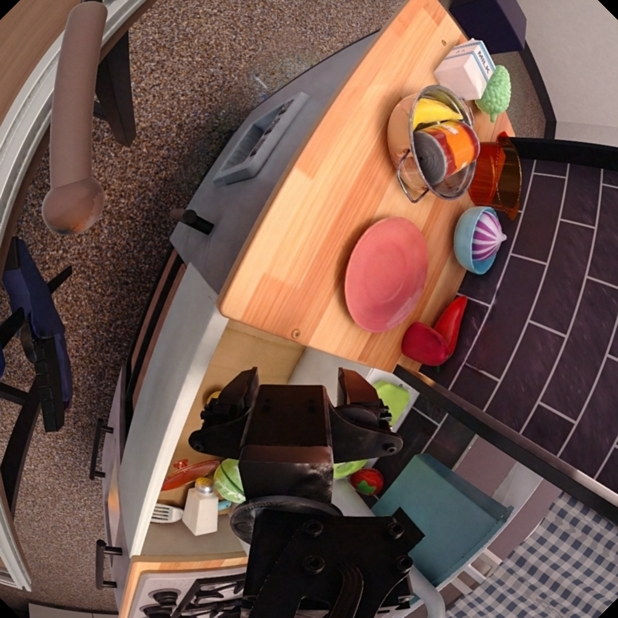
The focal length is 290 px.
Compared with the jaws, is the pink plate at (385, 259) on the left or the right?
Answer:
right
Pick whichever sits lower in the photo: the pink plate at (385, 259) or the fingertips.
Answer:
the fingertips
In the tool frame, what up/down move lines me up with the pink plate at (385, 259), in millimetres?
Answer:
up: 71 mm
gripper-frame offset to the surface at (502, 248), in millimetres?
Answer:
right: 229 mm, up: 84 mm, forward: 124 mm
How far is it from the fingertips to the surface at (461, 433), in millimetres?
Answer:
225 mm
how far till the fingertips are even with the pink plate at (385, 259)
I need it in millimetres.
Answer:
68 mm
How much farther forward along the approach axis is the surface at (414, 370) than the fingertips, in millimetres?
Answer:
119 mm
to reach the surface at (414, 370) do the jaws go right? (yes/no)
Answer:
yes
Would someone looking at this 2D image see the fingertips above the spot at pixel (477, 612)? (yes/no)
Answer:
yes
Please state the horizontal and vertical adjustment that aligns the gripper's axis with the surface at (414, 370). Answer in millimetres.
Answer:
right: 128 mm, down: 61 mm
